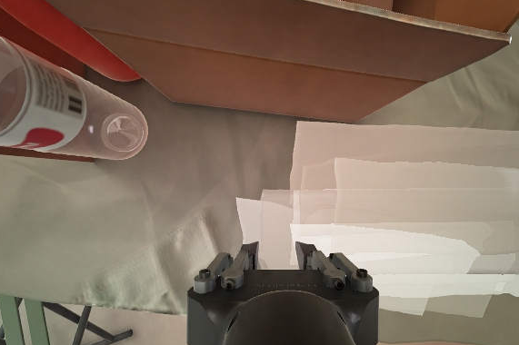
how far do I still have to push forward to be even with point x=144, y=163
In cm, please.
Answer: 4.7
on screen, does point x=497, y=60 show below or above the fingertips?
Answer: above
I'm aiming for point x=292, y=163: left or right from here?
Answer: right
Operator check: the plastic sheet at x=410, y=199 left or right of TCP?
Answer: right
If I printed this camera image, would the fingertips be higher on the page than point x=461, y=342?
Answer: yes
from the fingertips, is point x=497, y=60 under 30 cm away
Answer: no
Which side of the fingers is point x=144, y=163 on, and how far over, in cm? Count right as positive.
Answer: -15.1
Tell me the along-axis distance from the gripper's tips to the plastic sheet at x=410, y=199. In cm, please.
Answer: 2.7
